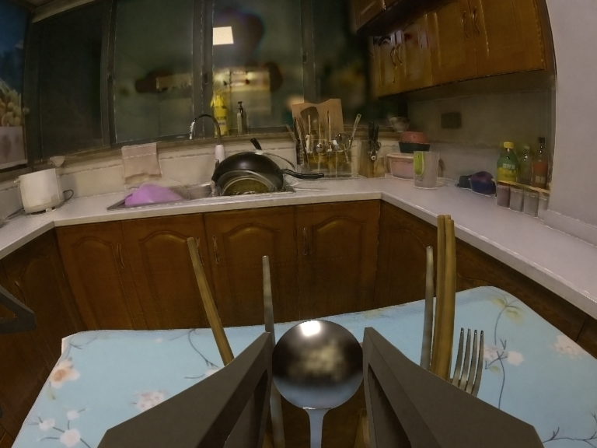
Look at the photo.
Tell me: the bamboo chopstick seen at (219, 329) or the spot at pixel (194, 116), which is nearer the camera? the bamboo chopstick seen at (219, 329)
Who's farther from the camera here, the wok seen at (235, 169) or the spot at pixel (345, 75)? the spot at pixel (345, 75)
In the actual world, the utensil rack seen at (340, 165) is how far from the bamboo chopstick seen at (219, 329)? 1.45 metres
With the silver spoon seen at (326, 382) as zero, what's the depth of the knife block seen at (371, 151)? 1.47 metres
